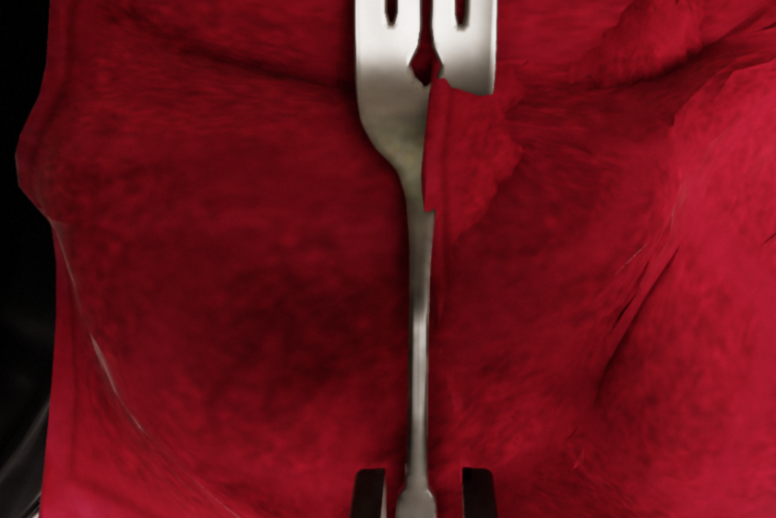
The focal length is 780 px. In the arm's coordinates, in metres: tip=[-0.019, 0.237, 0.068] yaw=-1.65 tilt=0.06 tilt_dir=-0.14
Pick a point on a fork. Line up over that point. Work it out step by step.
Fork: at (399, 122)
Where the gripper would land: (427, 497)
Offset right in the image ~ -0.006 m
Offset up in the image ~ 0.084 m
Image right, in the arm's axes = (cos(yaw), sin(yaw)) = (cos(-1.65), sin(-1.65)) = (-0.079, -0.997)
Image up, in the arm's axes = (-sin(yaw), cos(yaw)) = (0.997, -0.079)
Move = offset right * image right + offset up * image up = -0.006 * (-0.079, -0.997) + 0.084 * (0.997, -0.079) = (0.084, -0.001) m
New position = tip + move = (-0.019, 0.237) + (0.084, -0.001) = (0.065, 0.236) m
Length of the move = sqrt(0.084**2 + (-0.001)**2) = 0.084 m
Lined up before the move (within 0.02 m)? 0.084 >= 0.02, so no
